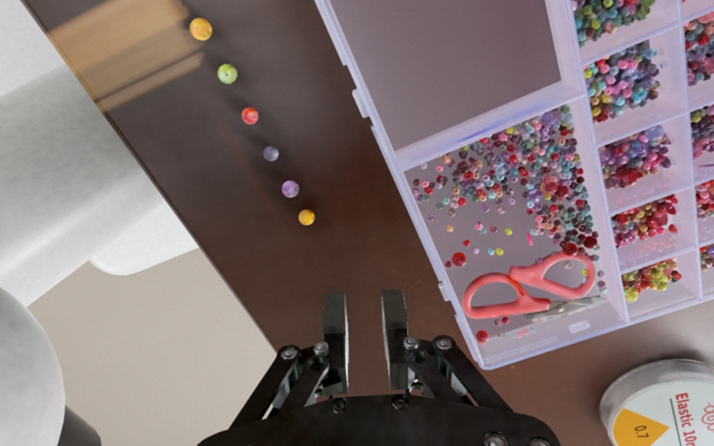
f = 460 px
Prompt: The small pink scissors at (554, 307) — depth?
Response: ~21.6cm

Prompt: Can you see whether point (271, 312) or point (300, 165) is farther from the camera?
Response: point (271, 312)

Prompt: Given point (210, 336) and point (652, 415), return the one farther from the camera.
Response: point (210, 336)

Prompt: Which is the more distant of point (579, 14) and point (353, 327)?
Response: point (353, 327)

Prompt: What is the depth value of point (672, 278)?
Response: ~21.2cm

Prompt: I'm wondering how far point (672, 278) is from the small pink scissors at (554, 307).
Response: ~5.4cm

